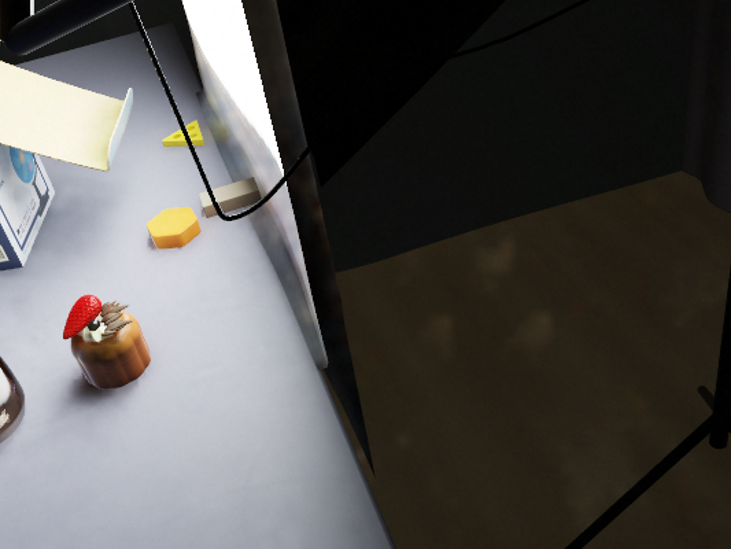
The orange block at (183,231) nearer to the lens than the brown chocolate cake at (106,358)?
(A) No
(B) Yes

A

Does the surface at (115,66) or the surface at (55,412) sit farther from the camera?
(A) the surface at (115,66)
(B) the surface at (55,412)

A

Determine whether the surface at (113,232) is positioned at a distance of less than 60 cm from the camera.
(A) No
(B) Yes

A

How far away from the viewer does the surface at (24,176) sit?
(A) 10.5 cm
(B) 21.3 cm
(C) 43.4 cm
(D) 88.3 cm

D

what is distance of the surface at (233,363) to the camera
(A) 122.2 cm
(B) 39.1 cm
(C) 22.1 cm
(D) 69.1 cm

D

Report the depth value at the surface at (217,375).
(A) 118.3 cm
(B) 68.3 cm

B

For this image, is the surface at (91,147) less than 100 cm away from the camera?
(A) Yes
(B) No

A

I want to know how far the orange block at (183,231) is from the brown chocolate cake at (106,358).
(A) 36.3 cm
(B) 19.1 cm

B

